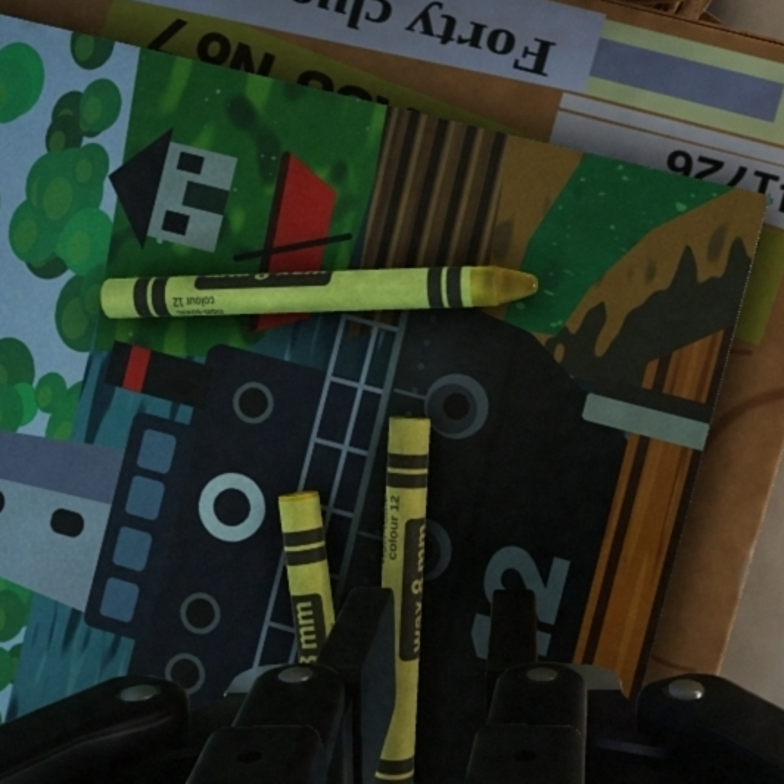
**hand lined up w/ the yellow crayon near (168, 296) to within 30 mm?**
No.

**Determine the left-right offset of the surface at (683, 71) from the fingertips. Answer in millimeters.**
46 mm to the right to line up with the surface at (683, 71).

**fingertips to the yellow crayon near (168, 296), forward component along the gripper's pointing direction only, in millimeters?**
Approximately 40 mm.

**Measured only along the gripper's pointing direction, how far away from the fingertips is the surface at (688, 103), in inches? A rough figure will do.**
2 in more.

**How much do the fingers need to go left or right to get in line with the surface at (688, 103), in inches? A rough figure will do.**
I'd say 2 in to the right.

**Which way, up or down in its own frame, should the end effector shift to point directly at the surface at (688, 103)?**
In the gripper's own frame, pointing straight at the surface at (688, 103) requires the gripper to move up.

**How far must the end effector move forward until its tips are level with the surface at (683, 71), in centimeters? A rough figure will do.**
5 cm ahead.

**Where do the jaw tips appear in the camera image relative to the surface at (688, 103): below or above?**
In the camera image, the jaw tips are below the surface at (688, 103).

